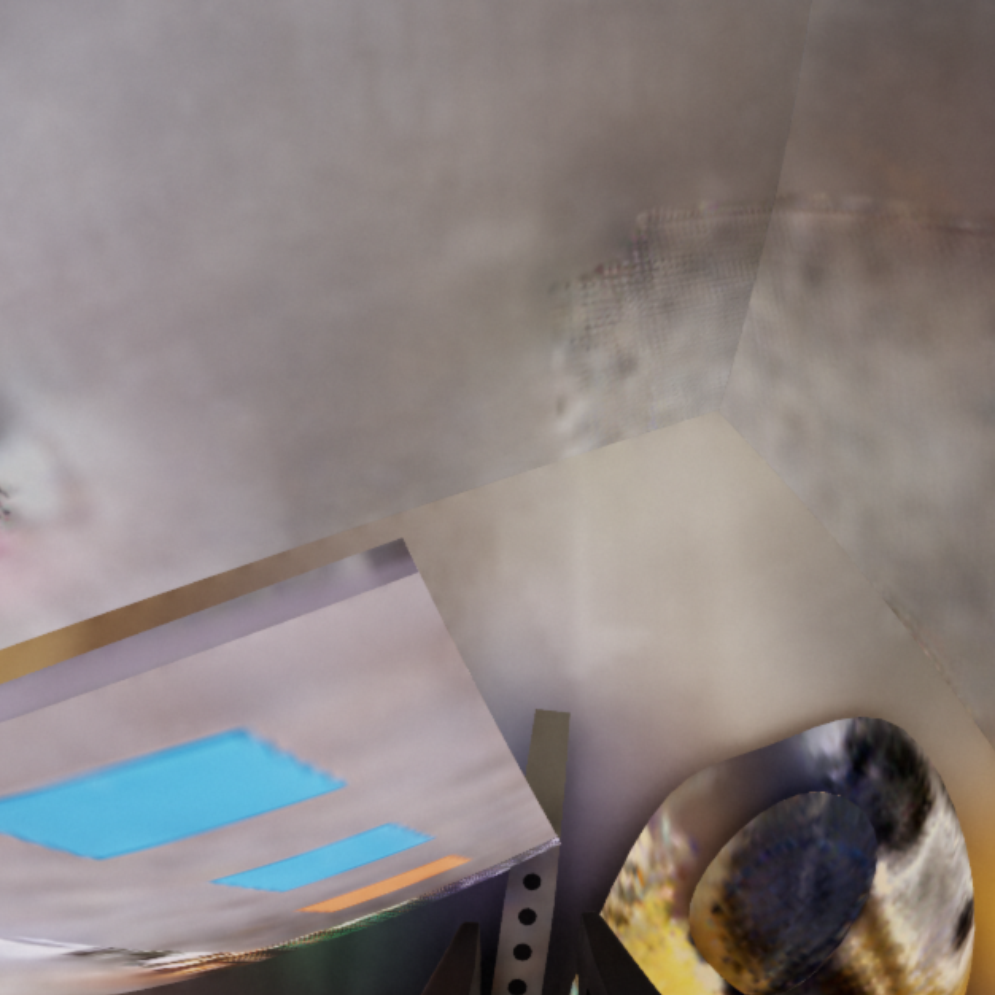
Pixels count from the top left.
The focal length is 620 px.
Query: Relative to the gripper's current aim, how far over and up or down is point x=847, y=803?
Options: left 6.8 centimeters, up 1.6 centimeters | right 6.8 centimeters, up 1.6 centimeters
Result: right 6.8 centimeters, up 1.6 centimeters
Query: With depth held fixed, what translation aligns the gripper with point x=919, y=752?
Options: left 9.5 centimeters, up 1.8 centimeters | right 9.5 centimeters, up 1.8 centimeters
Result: right 9.5 centimeters, up 1.8 centimeters
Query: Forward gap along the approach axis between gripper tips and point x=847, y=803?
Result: 1.3 centimeters.
